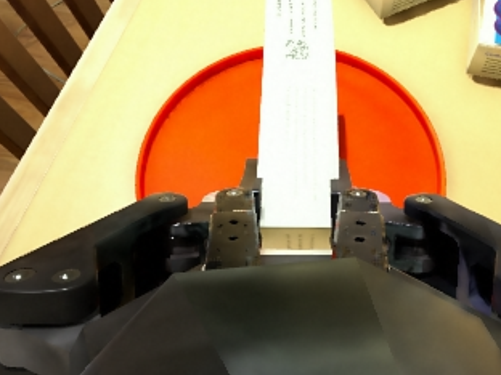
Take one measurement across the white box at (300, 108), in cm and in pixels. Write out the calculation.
Physical size ≈ 2.8 cm
Edge pixels: (260, 108), (337, 108)
Size in the image = 337 − 260 = 77 px
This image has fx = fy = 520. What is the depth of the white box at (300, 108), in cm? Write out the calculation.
Distance = focal length × physical size / size in the image = 520 × 2.8 / 77 = 18.9 cm
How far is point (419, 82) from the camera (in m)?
0.309
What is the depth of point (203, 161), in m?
0.278
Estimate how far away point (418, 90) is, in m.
0.306
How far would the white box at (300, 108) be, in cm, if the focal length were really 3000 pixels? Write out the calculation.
Distance = focal length × physical size / size in the image = 3000 × 2.8 / 77 = 109.1 cm
